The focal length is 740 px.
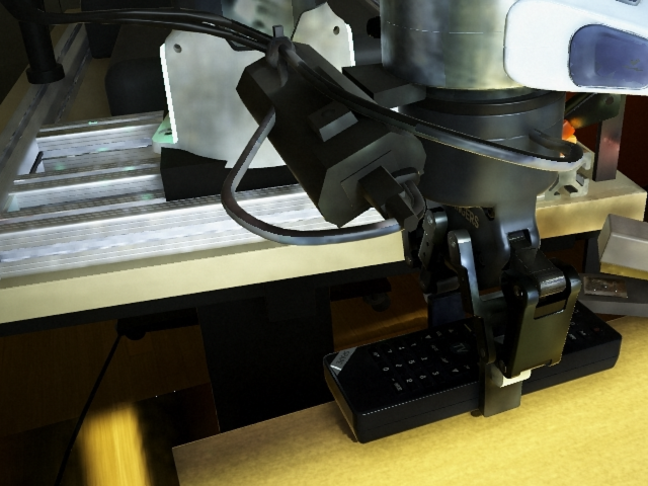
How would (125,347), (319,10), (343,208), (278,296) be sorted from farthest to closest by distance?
(125,347)
(278,296)
(319,10)
(343,208)

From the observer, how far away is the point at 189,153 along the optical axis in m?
0.571

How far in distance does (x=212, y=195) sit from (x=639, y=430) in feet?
1.109

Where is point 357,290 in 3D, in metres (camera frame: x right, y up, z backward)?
(0.080, -0.111, -1.739)

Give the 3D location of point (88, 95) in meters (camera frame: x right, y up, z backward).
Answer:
(-0.300, 0.188, -0.944)

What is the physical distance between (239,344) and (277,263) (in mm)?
119

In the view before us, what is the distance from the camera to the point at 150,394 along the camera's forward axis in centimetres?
159.7

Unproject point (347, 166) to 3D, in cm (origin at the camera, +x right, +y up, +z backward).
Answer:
(0.8, 2.6, -24.8)

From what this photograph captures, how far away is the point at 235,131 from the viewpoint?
544 mm

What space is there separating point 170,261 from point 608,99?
361mm

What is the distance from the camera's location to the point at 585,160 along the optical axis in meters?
0.580

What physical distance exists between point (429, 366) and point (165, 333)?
1.477 meters

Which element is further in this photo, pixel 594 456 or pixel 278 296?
pixel 278 296

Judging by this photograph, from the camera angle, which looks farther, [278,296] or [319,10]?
[278,296]

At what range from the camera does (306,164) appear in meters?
0.264

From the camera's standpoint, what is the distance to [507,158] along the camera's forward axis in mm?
246

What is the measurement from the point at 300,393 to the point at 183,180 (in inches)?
9.57

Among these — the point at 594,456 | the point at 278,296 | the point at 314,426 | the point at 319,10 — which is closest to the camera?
the point at 594,456

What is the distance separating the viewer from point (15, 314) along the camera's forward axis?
1.783 ft

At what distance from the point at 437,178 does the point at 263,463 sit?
0.564 ft

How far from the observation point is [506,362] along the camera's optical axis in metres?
0.338

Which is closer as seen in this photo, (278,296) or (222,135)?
(222,135)

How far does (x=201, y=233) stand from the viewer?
55.3 cm
